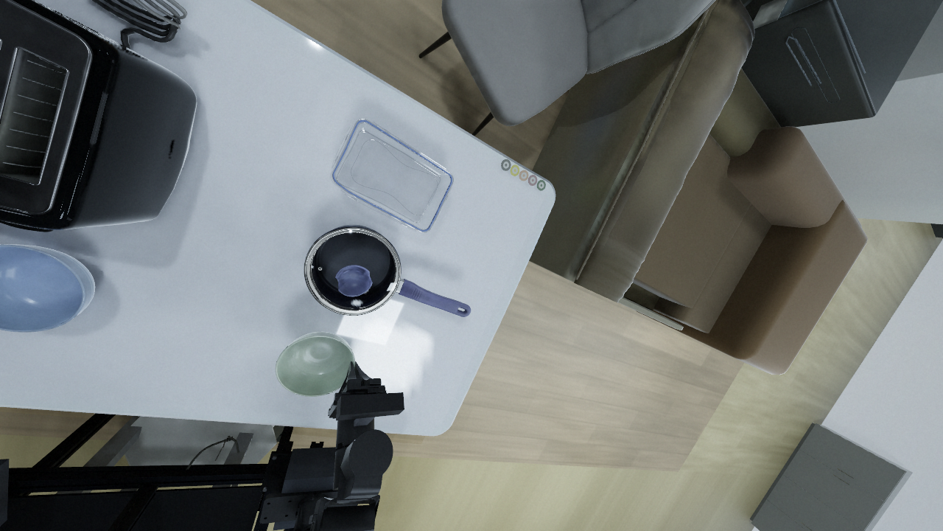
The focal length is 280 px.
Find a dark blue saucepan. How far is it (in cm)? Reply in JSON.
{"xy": [410, 290], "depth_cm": 57.1}
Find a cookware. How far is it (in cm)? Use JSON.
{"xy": [366, 282], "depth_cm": 49.5}
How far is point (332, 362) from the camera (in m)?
0.587
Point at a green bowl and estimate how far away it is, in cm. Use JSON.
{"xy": [311, 371], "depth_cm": 57.2}
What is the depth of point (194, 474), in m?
0.671
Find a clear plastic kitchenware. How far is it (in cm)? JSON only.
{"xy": [415, 177], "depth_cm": 52.7}
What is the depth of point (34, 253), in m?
0.429
